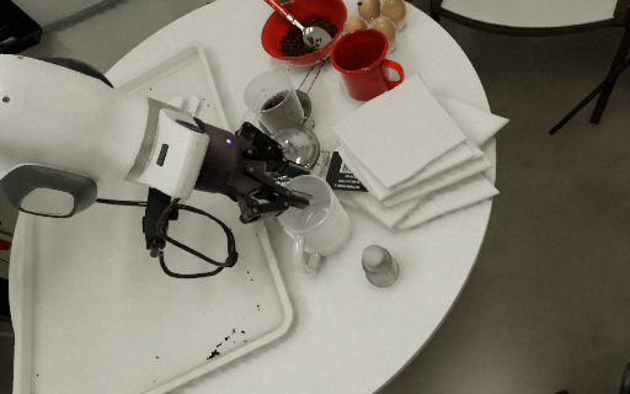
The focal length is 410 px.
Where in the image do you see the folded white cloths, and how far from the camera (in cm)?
[422, 124], 54.4 cm

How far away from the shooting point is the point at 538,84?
55.21 inches

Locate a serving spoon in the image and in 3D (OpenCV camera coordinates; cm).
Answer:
(275,5), at (-7.5, -35.9, 76.7)

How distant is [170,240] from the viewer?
0.451 meters

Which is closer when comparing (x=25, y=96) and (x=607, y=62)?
(x=25, y=96)

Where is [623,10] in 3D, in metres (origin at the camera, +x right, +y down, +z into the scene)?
(0.697, -0.422, 0.926)

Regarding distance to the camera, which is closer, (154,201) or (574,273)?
(154,201)

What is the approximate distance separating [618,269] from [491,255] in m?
0.311

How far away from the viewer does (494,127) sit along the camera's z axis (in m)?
0.557

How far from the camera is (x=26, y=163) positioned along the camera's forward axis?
368 mm

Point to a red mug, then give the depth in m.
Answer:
[372,74], 0.628 m

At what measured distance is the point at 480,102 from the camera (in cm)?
61.7

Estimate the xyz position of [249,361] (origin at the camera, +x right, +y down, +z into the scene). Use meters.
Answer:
(-0.089, 0.221, 0.551)

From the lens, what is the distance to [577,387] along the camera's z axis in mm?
1005

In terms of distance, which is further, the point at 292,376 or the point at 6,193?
the point at 292,376

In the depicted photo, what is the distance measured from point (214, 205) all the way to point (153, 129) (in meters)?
0.307

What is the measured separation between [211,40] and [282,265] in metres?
0.559

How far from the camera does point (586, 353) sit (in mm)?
1029

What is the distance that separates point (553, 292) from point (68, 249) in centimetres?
116.6

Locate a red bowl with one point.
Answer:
(338, 8)

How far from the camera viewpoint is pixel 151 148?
0.384 m
